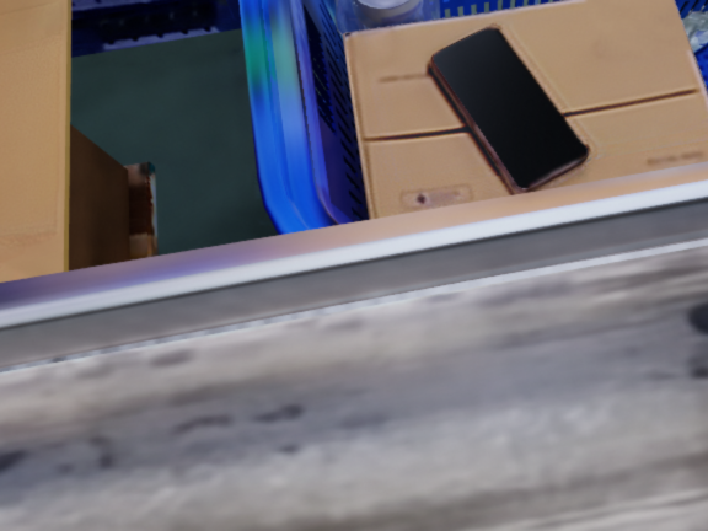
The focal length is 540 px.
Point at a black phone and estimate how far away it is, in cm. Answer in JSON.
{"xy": [540, 138], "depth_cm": 48.1}
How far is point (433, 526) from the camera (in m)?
0.200
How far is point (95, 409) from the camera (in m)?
0.215
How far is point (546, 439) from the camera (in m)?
0.207
